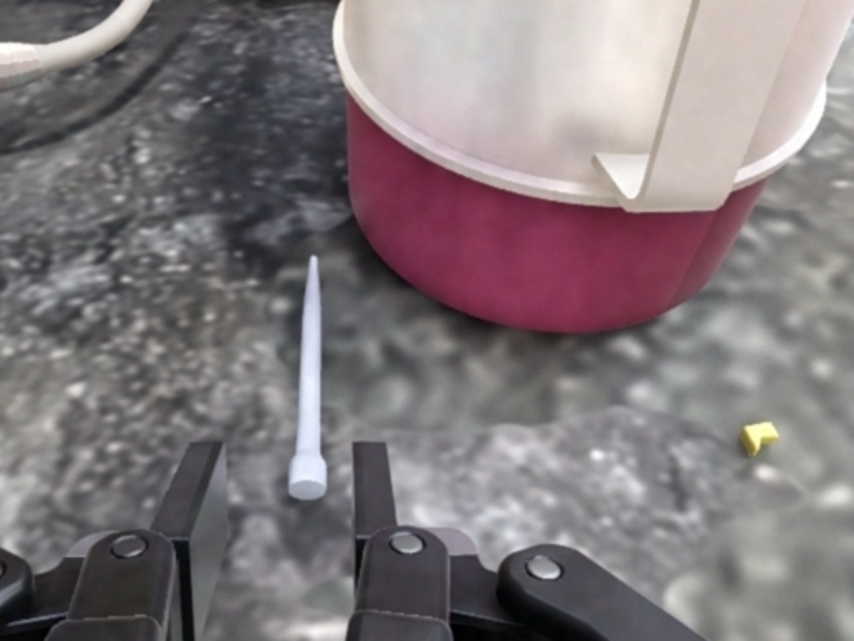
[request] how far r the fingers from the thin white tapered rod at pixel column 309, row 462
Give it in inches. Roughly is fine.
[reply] Approx. 2 in.
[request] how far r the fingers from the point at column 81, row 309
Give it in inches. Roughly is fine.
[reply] Approx. 5 in.
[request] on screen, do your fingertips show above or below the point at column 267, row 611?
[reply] Above.
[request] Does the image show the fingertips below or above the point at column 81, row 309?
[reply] Below.
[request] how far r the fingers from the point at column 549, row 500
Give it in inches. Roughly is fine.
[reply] Approx. 4 in.
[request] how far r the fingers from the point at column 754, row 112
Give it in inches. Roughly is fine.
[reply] Approx. 4 in.
